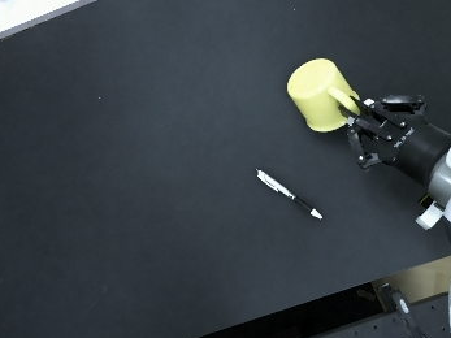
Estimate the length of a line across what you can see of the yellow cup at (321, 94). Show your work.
Physical size ≈ 12.0 cm
Edges: (302, 65), (343, 125)
Apparent size = √((343 - 302)² + (125 - 65)²) = 73 px
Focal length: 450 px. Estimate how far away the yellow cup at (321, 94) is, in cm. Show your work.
Distance from the camera = focal length × physical size / apparent size = 450 × 12.0 / 73 = 74.0 cm
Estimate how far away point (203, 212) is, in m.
0.803
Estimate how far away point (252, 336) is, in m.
1.319
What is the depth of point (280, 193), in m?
0.785
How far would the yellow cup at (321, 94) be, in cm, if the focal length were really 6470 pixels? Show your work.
Distance from the camera = focal length × physical size / apparent size = 6470 × 12.0 / 73 = 1063.6 cm
